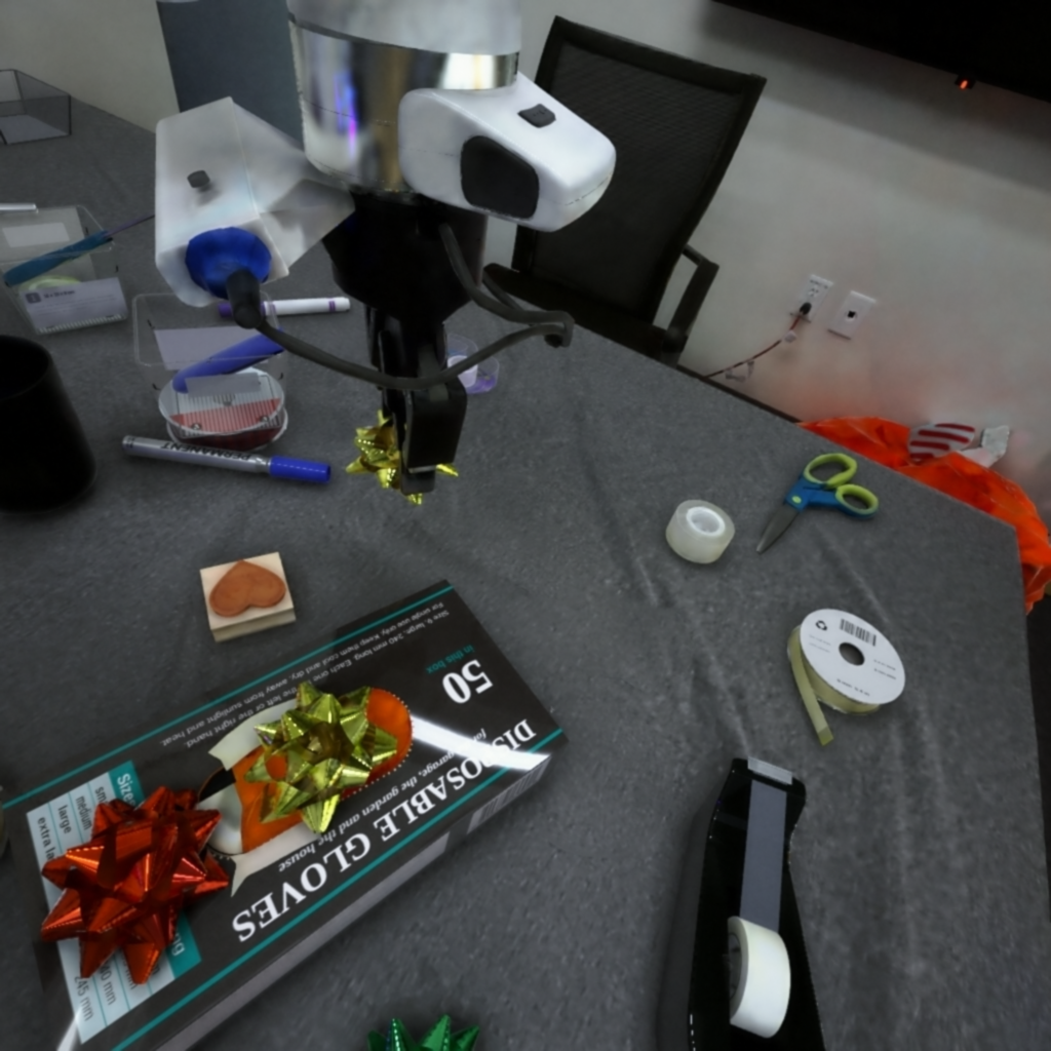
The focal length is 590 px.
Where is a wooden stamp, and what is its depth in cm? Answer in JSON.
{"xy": [262, 582], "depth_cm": 40.0}
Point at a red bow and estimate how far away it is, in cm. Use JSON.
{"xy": [163, 869], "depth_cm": 23.9}
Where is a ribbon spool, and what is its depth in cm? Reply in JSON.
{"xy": [828, 666], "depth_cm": 44.0}
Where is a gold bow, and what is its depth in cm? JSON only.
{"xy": [384, 469], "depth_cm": 36.8}
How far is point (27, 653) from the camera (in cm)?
36.4
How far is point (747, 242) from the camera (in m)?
1.682
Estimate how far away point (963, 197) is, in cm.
139.7
